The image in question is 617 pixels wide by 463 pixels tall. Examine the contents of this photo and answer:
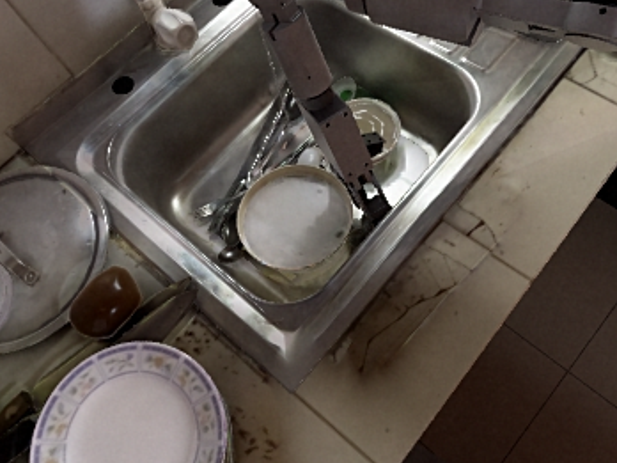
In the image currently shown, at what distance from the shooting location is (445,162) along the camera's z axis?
632 millimetres

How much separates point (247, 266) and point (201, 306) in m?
0.19

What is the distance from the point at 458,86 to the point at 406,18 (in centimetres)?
29.4

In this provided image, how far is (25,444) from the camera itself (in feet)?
1.77

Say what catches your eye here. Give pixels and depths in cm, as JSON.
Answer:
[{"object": "white round plate", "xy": [117, 430], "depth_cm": 52.3}]

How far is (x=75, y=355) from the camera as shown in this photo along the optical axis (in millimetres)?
592

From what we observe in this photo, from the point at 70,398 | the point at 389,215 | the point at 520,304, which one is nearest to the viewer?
the point at 70,398

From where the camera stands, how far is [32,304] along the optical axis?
0.61m

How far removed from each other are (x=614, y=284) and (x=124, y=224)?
130.8 cm

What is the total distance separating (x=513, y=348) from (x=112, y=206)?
1.11m

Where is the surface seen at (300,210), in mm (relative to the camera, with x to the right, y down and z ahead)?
(-10, -30, 742)

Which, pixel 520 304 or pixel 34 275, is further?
pixel 520 304

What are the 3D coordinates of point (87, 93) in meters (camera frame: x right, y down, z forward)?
(-0.306, -0.193, 0.738)

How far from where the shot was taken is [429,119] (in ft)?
2.66

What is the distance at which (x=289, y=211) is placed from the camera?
2.437 ft

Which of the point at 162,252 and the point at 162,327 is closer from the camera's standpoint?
the point at 162,327

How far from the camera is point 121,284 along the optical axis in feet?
1.88

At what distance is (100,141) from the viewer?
717 millimetres
